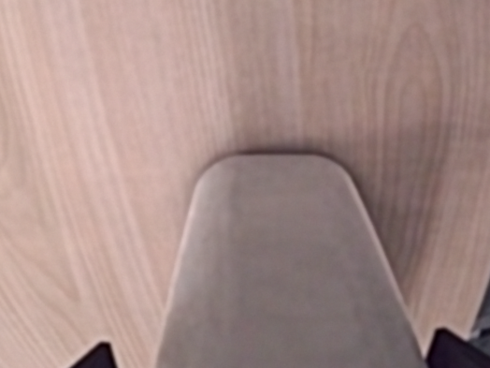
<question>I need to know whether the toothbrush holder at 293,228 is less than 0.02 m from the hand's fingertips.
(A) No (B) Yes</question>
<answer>A</answer>
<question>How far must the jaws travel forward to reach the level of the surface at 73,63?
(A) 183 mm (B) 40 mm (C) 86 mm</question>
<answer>C</answer>
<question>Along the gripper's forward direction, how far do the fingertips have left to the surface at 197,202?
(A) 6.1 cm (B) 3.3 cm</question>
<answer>A</answer>
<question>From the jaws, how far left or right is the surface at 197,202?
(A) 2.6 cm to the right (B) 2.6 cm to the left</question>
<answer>B</answer>
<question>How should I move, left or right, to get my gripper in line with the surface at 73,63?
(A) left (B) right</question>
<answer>A</answer>
